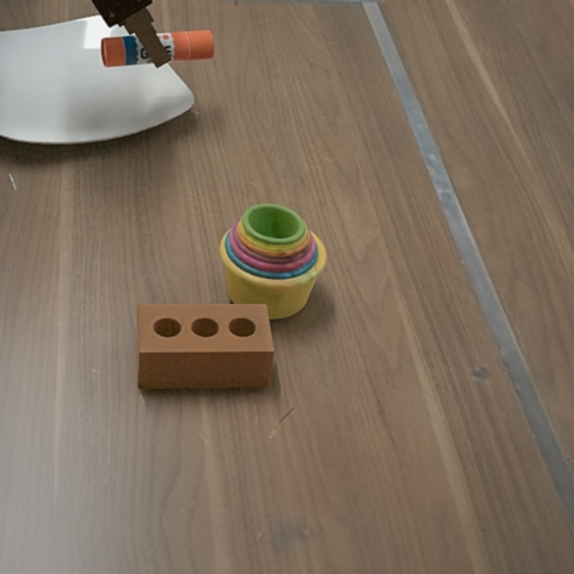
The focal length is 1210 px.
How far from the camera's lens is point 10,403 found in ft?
2.905

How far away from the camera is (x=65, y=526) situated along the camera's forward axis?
80.8 centimetres

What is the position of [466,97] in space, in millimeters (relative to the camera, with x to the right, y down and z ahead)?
(191, -202, 1285)

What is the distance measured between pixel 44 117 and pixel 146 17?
14.9 centimetres

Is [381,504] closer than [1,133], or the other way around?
[381,504]

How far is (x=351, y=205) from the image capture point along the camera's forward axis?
111.6 cm

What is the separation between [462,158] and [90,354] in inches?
17.94

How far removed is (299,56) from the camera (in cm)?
131.1

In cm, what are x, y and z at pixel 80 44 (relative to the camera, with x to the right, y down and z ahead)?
(-21.5, -25.2, 125.5)

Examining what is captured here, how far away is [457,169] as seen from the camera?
3.870 ft

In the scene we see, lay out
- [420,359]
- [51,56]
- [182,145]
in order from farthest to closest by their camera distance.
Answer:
[51,56]
[182,145]
[420,359]

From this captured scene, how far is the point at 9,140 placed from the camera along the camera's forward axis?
44.62 inches

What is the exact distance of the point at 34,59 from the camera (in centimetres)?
123.1

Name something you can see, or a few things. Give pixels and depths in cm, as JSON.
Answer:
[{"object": "small yellow stacking cup", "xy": [258, 243], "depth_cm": 94.4}, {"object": "green stacking cup", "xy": [279, 218], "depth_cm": 98.0}, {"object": "brown block", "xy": [226, 360], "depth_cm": 90.0}, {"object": "stacking cups", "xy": [285, 295], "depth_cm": 96.2}, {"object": "teal stacking cup", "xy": [237, 260], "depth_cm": 95.6}, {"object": "pink stacking cup", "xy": [300, 264], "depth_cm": 95.5}]

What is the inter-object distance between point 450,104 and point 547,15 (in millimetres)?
263

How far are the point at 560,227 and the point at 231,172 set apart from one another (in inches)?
12.24

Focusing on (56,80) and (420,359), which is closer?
(420,359)

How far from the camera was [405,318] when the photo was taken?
1.005 meters
